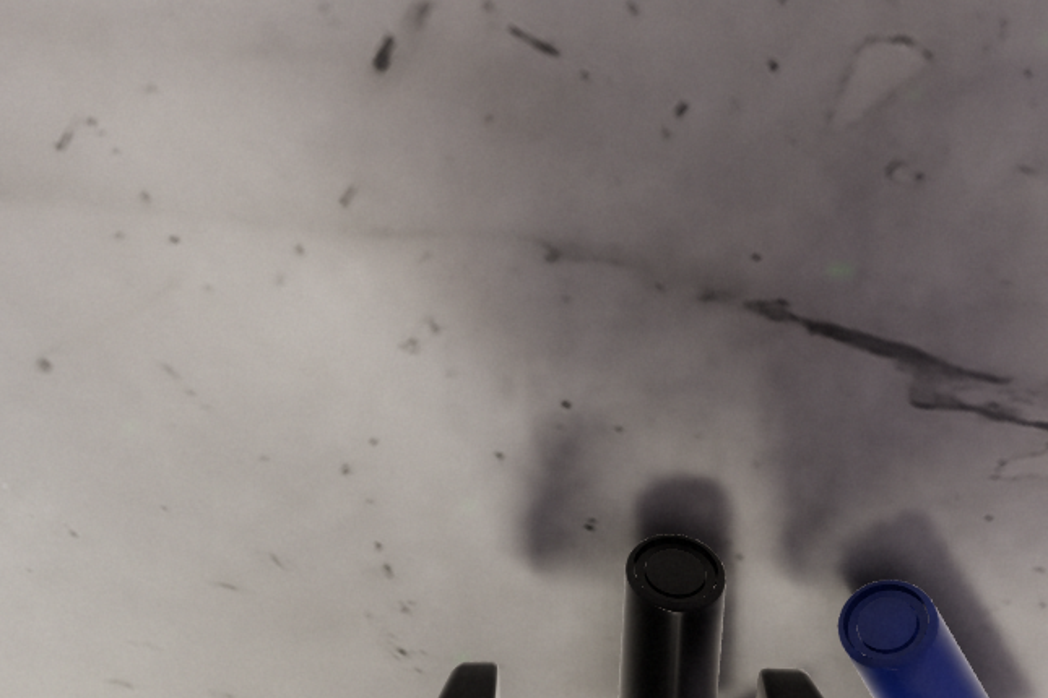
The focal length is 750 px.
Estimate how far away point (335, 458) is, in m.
0.10
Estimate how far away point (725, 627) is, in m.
0.11
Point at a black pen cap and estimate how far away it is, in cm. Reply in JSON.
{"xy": [689, 625], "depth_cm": 9.2}
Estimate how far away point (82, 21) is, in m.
0.08
